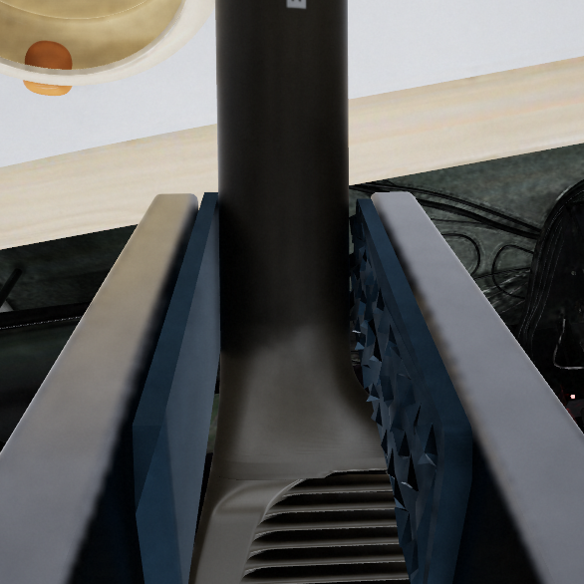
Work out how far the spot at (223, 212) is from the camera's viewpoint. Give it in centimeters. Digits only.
8.8
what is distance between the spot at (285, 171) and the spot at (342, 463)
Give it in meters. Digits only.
0.041
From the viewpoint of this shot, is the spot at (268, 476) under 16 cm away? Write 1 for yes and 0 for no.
1
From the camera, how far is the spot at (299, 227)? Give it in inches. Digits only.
3.3
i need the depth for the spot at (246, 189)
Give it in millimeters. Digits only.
84
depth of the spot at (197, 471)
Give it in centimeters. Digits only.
6.4
